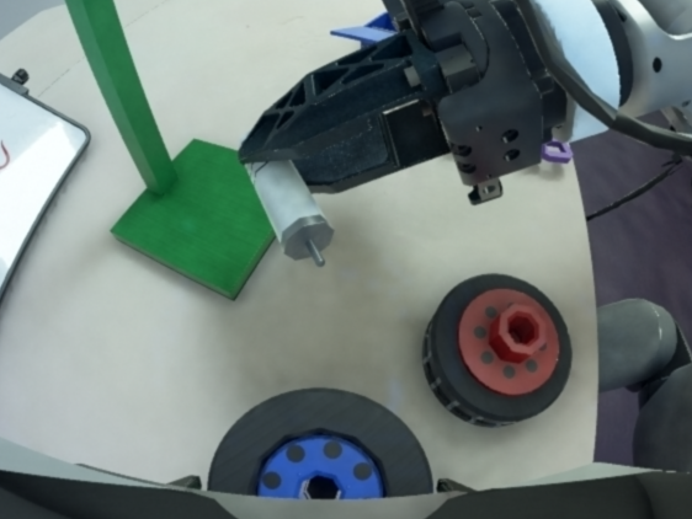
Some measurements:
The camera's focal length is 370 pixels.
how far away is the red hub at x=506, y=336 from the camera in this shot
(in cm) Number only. 13.7
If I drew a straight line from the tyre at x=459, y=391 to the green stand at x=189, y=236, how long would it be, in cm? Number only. 15.8
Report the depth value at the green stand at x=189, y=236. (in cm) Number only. 19.2
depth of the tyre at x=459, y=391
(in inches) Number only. 5.5
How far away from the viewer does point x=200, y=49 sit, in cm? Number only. 33.9
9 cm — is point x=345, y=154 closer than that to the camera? Nope.
